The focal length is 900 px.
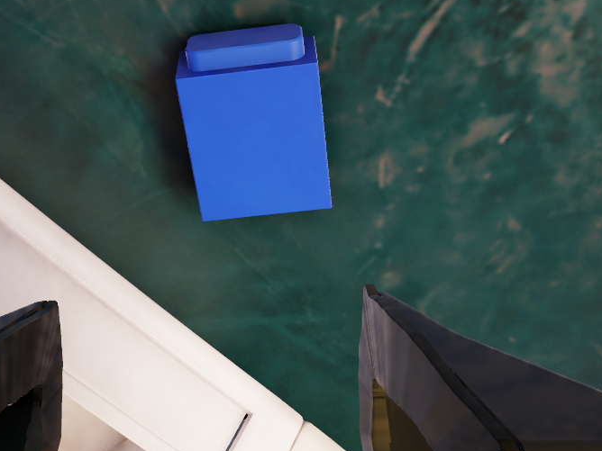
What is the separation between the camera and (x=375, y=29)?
210 mm

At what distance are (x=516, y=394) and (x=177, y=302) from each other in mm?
173

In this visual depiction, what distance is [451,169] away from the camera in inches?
9.15

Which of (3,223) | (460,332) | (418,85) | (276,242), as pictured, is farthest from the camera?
(460,332)

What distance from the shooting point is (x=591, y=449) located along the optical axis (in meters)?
0.07

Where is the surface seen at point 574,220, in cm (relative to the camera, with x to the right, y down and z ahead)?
(7.2, -0.1, 24.3)

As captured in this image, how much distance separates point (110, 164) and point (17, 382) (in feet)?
0.36

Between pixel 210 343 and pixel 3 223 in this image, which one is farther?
pixel 210 343

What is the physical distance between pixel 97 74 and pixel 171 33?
21 millimetres

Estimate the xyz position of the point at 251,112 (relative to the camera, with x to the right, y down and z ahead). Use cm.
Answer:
(-1.1, -2.6, 20.3)

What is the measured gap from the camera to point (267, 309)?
0.26 metres

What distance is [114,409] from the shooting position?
208 millimetres

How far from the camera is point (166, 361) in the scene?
0.22 m

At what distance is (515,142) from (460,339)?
12.5 centimetres

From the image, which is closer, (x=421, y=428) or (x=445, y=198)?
(x=421, y=428)

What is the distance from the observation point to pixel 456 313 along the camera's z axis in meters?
0.26

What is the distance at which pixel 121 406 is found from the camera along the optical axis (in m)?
0.21
